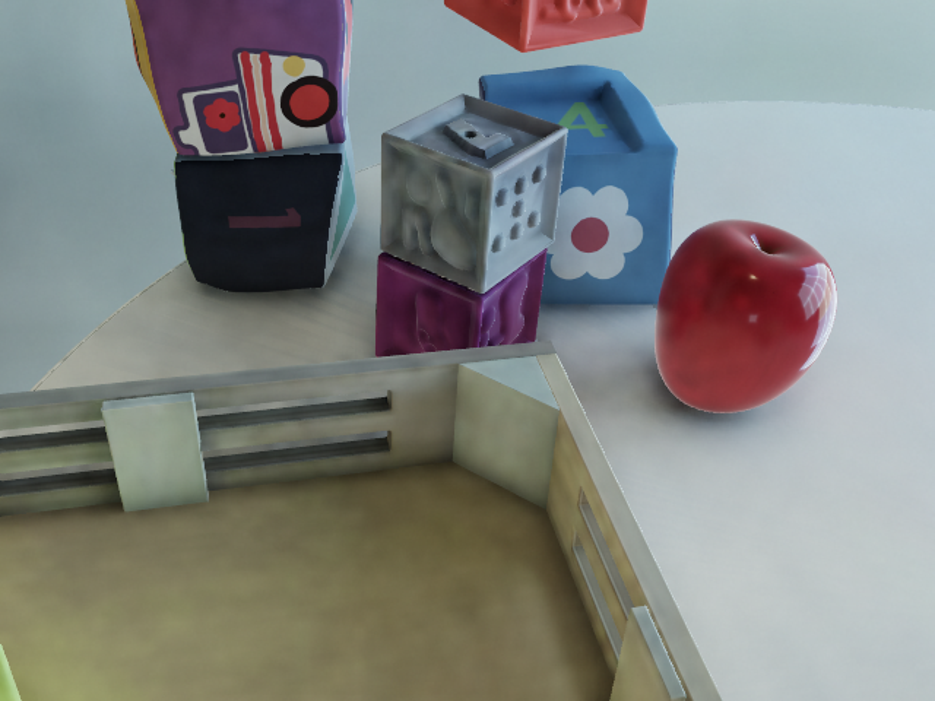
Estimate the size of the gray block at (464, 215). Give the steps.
Actual size ≈ 8.1 cm
Opposite edges: (456, 283), (479, 99)
Size in pixels = sqrt((479 - 456)^2 + (283 - 99)^2) = 185 px
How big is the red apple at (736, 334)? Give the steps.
Actual size ≈ 8.3 cm
Opposite edges: (711, 411), (773, 226)
Size in pixels = sqrt((773 - 711)^2 + (411 - 226)^2) = 195 px
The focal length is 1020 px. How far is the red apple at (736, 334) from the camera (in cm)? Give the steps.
Distance from the camera = focal length * actual size / size in pixels = 1020 * 8.3 / 195 = 43.4 cm
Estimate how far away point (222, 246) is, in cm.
47.9
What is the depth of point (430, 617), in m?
0.344
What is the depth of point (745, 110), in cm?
70.5
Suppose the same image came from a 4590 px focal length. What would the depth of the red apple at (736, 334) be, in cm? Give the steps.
Distance from the camera = focal length * actual size / size in pixels = 4590 * 8.3 / 195 = 195.4 cm
